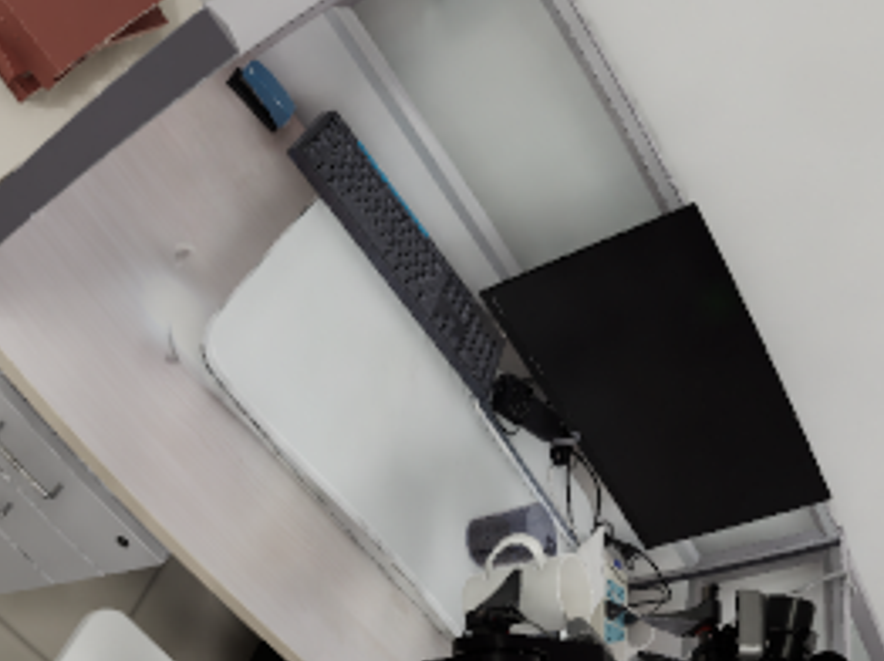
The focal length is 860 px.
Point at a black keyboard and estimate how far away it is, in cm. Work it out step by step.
Pixel: (362, 200)
Edges: (307, 126), (495, 377)
Size in the image = √((495 - 307)² + (377 - 126)²) = 314 px
Physical size ≈ 44.9 cm
Distance = focal length · physical size / size in the image = 860 · 44.9 / 314 = 123.0 cm
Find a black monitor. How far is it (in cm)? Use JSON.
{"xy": [652, 335], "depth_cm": 115.7}
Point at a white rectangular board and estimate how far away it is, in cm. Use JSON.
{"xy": [403, 426], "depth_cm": 109.3}
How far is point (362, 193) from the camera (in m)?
1.127
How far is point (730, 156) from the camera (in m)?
1.101
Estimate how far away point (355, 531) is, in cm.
102.0
